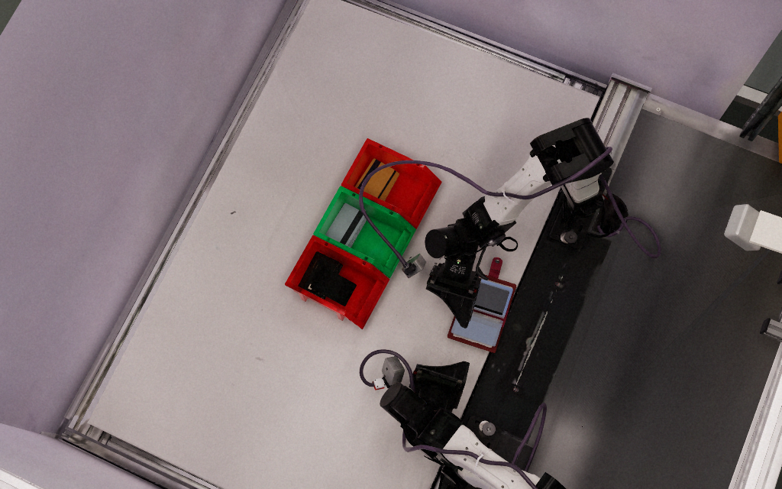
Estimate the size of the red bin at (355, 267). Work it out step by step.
Real size ≈ 18.8 cm
Opposite edges: (297, 261), (377, 303)
Size in pixels = √((377 - 297)² + (303 - 261)²) = 90 px
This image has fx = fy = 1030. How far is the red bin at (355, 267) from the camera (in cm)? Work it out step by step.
Distance = focal length · real size / size in pixels = 1030 · 18.8 / 90 = 215.2 cm
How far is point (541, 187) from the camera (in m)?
1.855
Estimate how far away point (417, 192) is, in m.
2.238
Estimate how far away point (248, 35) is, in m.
2.254
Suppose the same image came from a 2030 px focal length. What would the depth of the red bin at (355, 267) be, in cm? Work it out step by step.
Distance = focal length · real size / size in pixels = 2030 · 18.8 / 90 = 424.0 cm
